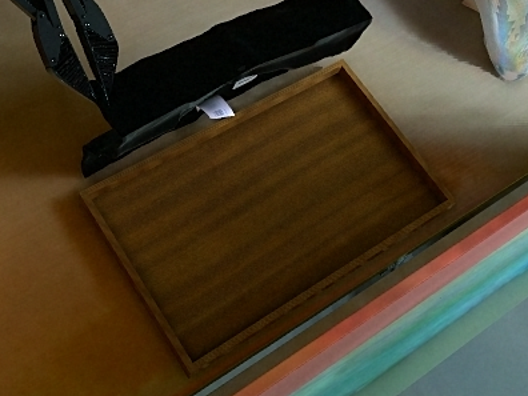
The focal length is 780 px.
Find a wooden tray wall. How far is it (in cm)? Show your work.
Pixel: (122, 262)
Edges: (81, 193), (193, 375)
Size in pixels = sqrt((193 - 81)^2 + (375 - 193)^2) = 214 px
Physical size ≈ 23.9 cm
Depth = focal length * physical size / size in pixels = 780 * 23.9 / 214 = 87.1 cm
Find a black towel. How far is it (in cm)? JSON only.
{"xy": [184, 76], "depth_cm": 77.1}
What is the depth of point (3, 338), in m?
0.82
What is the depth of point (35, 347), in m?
0.82
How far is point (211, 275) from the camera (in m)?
0.89
